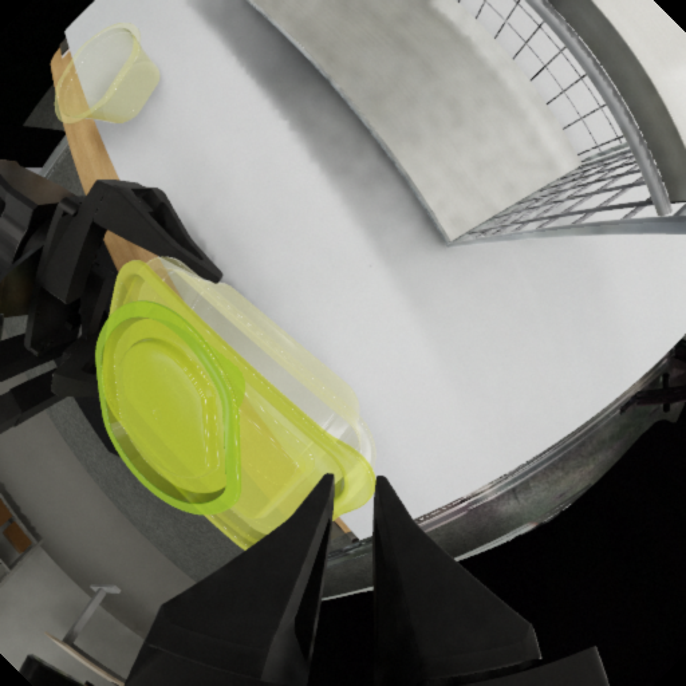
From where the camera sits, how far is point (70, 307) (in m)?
0.170

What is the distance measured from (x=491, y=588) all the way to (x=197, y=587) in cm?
104.2

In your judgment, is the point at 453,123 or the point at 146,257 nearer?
the point at 453,123

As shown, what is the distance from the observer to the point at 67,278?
122 millimetres

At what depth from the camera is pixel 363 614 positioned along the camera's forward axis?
2.624 ft

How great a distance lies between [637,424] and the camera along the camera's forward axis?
0.909m

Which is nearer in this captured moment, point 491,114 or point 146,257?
point 491,114

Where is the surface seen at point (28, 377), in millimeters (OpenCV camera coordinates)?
(-1597, 174, 1051)

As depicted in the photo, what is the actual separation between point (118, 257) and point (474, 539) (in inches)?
56.84

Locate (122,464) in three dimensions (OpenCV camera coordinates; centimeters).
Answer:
(-97.3, 53.5, 110.2)

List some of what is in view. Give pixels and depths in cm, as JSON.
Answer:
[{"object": "round clear container", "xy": [127, 81], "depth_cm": 15.5}]

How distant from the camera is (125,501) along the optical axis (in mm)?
1169

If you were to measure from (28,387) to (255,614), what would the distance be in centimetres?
66.1

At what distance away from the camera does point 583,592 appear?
474 millimetres

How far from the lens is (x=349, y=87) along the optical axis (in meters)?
0.177

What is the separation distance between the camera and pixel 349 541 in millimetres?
1103

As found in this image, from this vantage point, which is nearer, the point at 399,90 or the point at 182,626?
the point at 182,626

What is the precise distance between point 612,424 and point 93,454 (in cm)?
226.5
